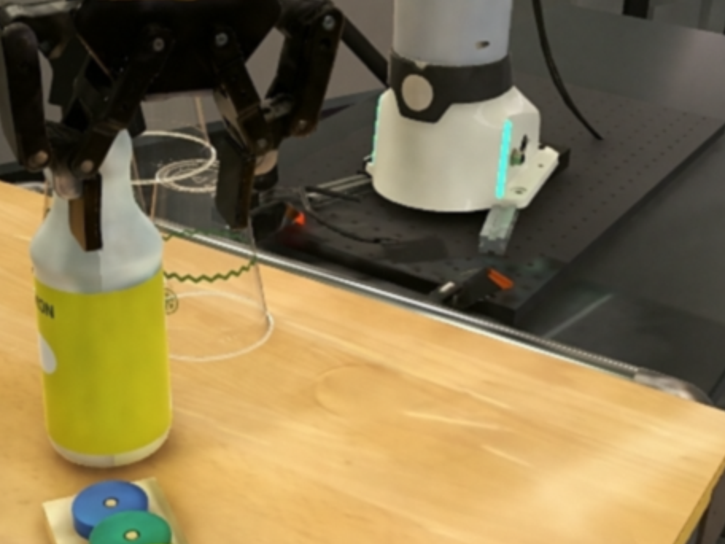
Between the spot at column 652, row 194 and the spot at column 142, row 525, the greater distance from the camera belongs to the spot at column 652, row 194.
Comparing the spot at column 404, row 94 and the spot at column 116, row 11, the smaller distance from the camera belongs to the spot at column 116, row 11.
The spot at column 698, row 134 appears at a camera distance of 1395 millimetres.
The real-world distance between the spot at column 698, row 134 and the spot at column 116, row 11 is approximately 1096 millimetres.
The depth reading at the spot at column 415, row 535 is 581 millimetres.
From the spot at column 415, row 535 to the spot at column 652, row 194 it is 757 millimetres.
